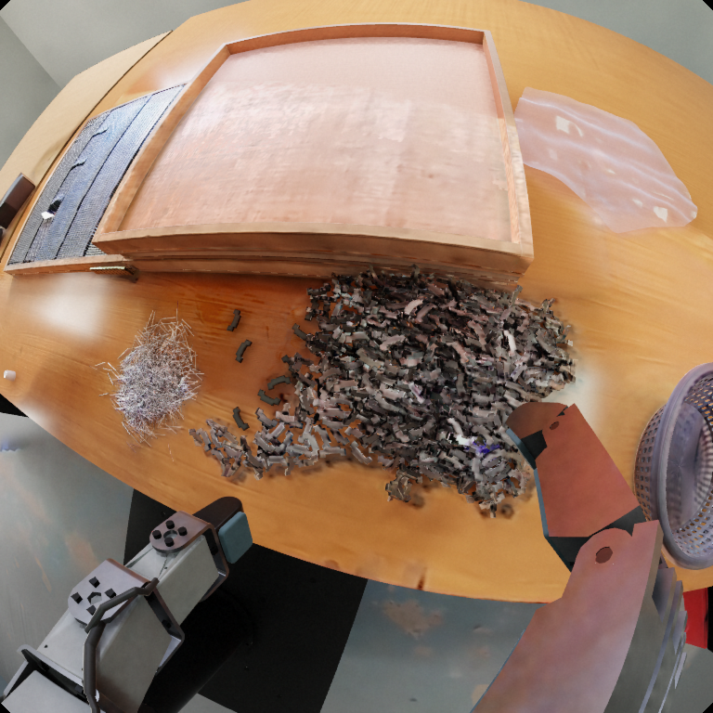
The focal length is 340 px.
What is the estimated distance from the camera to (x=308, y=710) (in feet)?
1.55

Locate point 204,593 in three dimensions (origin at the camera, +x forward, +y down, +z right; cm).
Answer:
(11.3, 10.3, -6.6)

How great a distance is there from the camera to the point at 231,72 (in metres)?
0.35

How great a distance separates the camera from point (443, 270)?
0.863 ft

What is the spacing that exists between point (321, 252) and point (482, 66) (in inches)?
13.12

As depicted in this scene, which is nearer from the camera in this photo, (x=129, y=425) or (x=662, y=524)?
(x=662, y=524)

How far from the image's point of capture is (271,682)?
502 mm

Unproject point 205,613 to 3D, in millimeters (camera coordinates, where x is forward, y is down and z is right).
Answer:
(479, 489, -287)

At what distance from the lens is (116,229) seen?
28.6cm

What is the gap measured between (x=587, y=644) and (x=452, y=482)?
22.6 centimetres

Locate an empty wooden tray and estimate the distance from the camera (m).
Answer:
(316,180), 0.264 m

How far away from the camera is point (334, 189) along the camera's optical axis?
0.26 metres

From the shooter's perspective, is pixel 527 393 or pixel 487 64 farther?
pixel 487 64

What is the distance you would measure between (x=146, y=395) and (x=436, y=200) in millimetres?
322

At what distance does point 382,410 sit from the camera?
0.26 metres

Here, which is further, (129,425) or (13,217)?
(13,217)

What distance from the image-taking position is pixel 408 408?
0.23 m

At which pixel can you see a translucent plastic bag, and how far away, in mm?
(639, 187), 292 mm

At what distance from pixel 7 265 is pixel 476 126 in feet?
2.57
